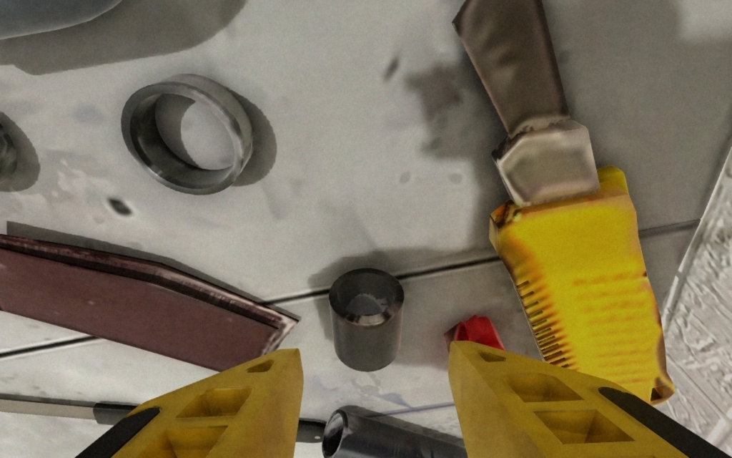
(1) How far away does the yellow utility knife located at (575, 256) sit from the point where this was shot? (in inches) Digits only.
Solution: 3.9
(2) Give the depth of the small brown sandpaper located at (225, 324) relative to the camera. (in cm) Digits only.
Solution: 12.3
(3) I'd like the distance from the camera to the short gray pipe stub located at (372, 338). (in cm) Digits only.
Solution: 10.0
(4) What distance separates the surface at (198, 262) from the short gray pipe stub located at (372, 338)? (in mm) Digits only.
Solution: 65
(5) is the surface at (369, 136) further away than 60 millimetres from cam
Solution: Yes.
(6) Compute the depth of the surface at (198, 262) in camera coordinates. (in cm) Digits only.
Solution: 11.2
